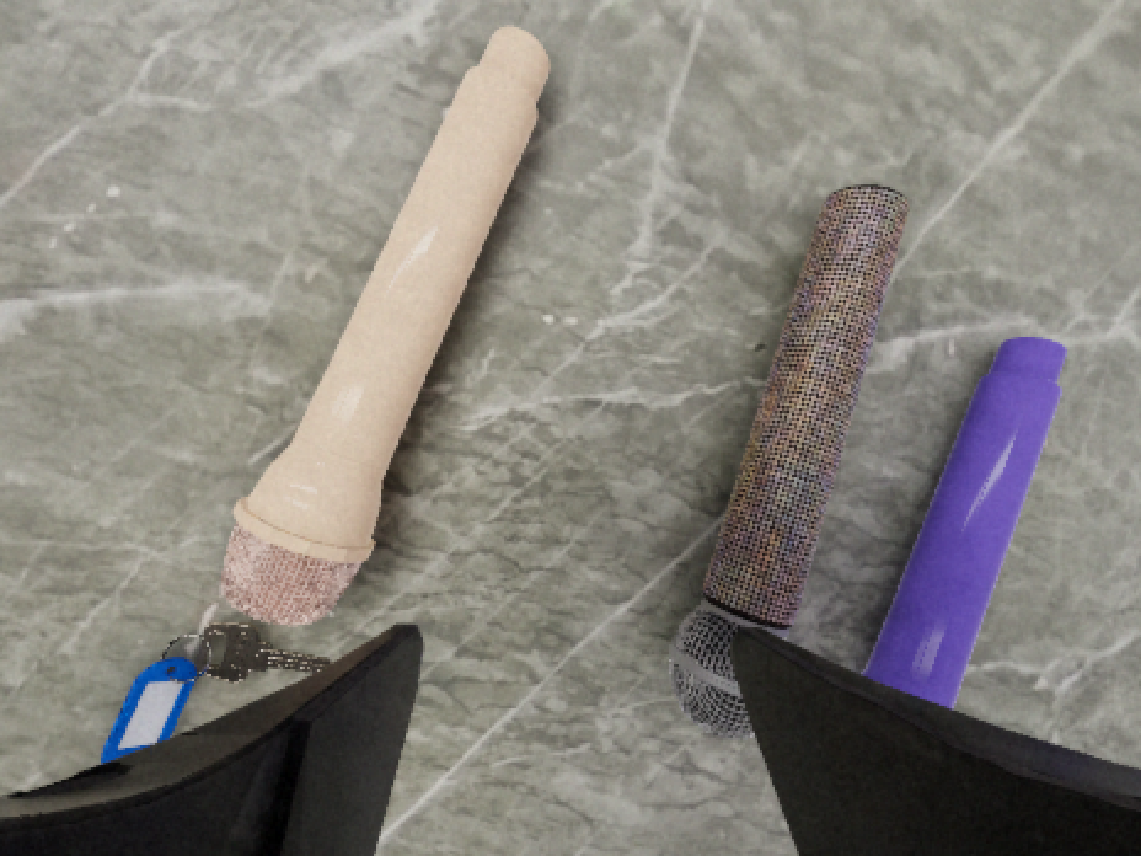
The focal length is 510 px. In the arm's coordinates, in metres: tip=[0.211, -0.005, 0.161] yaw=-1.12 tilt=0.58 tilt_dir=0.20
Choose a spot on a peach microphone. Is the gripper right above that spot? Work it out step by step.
Peach microphone: pixel (333, 520)
Where the gripper would land: (522, 517)
Error right in the picture ≈ -0.070 m
Error up in the picture ≈ 0.011 m
Picture right, in the arm's axes = (cos(yaw), sin(yaw)) = (cos(-1.12), sin(-1.12)) = (0.436, -0.900)
Picture up, in the arm's axes = (-sin(yaw), cos(yaw)) = (0.900, 0.436)
Move = error right × picture right + error up × picture up = -0.070 × (0.436, -0.900) + 0.011 × (0.900, 0.436) = (-0.021, 0.068) m
Goal = tip + move = (0.211, -0.005) + (-0.021, 0.068) = (0.190, 0.063) m
Distance to move = √((-0.021)² + 0.068²) = 0.071 m
Lined up (within 0.02 m)? 0.071 ≥ 0.02, so no
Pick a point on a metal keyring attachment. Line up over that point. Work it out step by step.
Metal keyring attachment: pixel (239, 655)
Where the gripper would land: (522, 517)
Error right in the picture ≈ -0.117 m
Error up in the picture ≈ -0.052 m
Picture right, in the arm's axes = (cos(yaw), sin(yaw)) = (cos(-1.12), sin(-1.12)) = (0.436, -0.900)
Picture up, in the arm's axes = (-sin(yaw), cos(yaw)) = (0.900, 0.436)
Move = error right × picture right + error up × picture up = -0.117 × (0.436, -0.900) + (-0.052) × (0.900, 0.436) = (-0.098, 0.083) m
Goal = tip + move = (0.211, -0.005) + (-0.098, 0.083) = (0.113, 0.078) m
Distance to move = √((-0.098)² + 0.083²) = 0.128 m
Lined up already (within 0.02 m)? 0.128 ≥ 0.02, so no
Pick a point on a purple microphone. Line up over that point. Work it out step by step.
Purple microphone: pixel (940, 640)
Where the gripper would land: (522, 517)
Error right in the picture ≈ 0.182 m
Error up in the picture ≈ -0.054 m
Picture right, in the arm's axes = (cos(yaw), sin(yaw)) = (cos(-1.12), sin(-1.12)) = (0.436, -0.900)
Picture up, in the arm's axes = (-sin(yaw), cos(yaw)) = (0.900, 0.436)
Move = error right × picture right + error up × picture up = 0.182 × (0.436, -0.900) + (-0.054) × (0.900, 0.436) = (0.031, -0.187) m
Goal = tip + move = (0.211, -0.005) + (0.031, -0.187) = (0.242, -0.192) m
Distance to move = √(0.031² + (-0.187)²) = 0.190 m
Lined up already (within 0.02 m)? 0.190 ≥ 0.02, so no
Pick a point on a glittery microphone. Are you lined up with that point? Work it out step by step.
Glittery microphone: pixel (810, 367)
Where the gripper would land: (522, 517)
Error right in the picture ≈ 0.115 m
Error up in the picture ≈ 0.065 m
Picture right, in the arm's axes = (cos(yaw), sin(yaw)) = (cos(-1.12), sin(-1.12)) = (0.436, -0.900)
Picture up, in the arm's axes = (-sin(yaw), cos(yaw)) = (0.900, 0.436)
Move = error right × picture right + error up × picture up = 0.115 × (0.436, -0.900) + 0.065 × (0.900, 0.436) = (0.109, -0.075) m
Goal = tip + move = (0.211, -0.005) + (0.109, -0.075) = (0.320, -0.080) m
Distance to move = √(0.109² + (-0.075)²) = 0.132 m
Lined up (within 0.02 m)? 0.132 ≥ 0.02, so no
